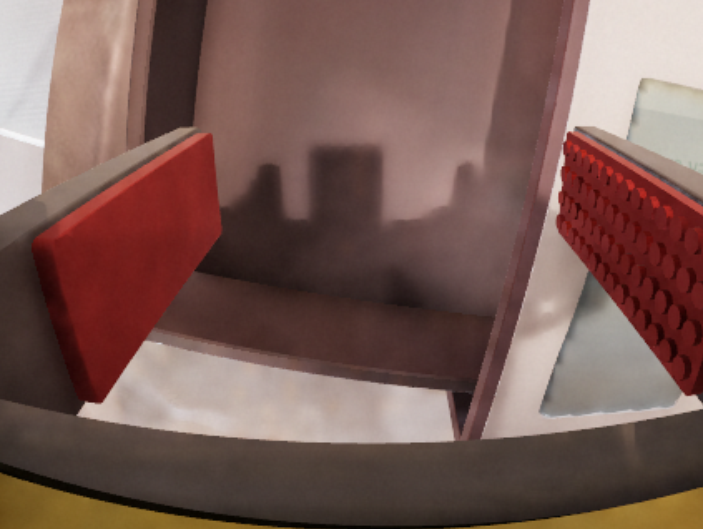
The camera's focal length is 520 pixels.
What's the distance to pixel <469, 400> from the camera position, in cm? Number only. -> 20.7
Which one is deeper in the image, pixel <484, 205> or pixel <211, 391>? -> pixel <211, 391>
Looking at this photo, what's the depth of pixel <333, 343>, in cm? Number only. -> 20.4
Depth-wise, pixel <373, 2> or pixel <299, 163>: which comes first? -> pixel <373, 2>
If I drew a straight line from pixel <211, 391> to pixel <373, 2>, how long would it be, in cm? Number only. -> 22.2
